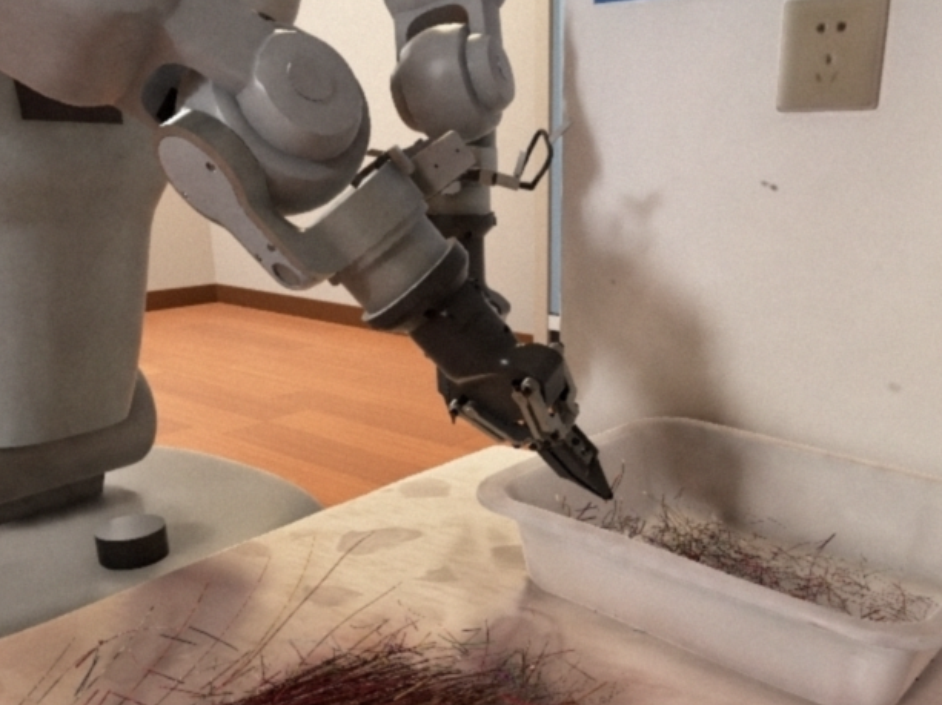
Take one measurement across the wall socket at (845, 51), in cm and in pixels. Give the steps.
Physical span ≈ 8.8 cm
Endpoints: (780, 46), (884, 54)
Span in the image = √((884 − 780)² + (54 − 46)²) = 104 px
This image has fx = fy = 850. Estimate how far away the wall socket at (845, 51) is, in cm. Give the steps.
Distance from the camera = focal length × physical span ÷ span in the image = 850 × 8.8 ÷ 104 = 71.9 cm
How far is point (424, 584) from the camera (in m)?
0.676
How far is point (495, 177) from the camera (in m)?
0.683
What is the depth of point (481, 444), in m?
1.944
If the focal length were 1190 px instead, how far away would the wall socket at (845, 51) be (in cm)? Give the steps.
Distance from the camera = focal length × physical span ÷ span in the image = 1190 × 8.8 ÷ 104 = 100.7 cm
